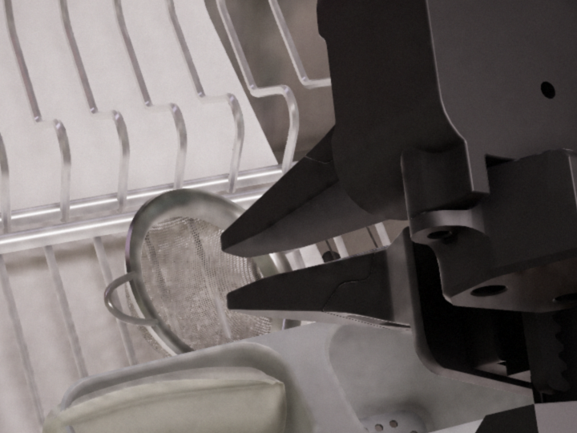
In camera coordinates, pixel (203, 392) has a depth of 0.483 m.
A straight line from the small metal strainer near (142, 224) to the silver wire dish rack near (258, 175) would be 0.086 m long.
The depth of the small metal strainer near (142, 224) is 0.585 m.
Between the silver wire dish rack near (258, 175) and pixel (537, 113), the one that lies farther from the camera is the silver wire dish rack near (258, 175).
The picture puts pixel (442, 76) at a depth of 0.257 m.
